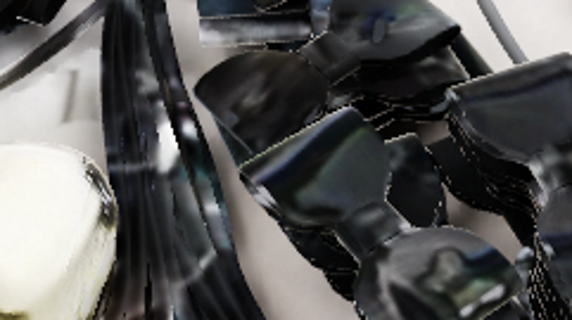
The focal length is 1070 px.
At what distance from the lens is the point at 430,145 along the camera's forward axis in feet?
0.931

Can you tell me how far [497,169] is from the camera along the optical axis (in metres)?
0.248

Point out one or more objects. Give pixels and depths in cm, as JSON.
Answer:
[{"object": "black bow", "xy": [359, 34], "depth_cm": 27.8}]

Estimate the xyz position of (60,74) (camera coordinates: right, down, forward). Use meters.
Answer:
(-0.068, -0.026, 0.326)

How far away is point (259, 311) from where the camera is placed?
25.8 centimetres

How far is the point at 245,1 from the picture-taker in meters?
0.303

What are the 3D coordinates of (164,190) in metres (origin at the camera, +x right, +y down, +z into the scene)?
(-0.031, 0.008, 0.275)

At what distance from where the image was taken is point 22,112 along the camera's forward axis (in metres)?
0.318

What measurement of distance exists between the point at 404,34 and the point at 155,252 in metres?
0.084

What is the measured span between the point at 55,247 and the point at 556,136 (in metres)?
0.118

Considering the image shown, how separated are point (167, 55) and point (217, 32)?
0.016 meters

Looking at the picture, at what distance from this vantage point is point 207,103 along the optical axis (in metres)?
0.273

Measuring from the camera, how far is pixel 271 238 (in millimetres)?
280

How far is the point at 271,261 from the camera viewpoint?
10.83 inches
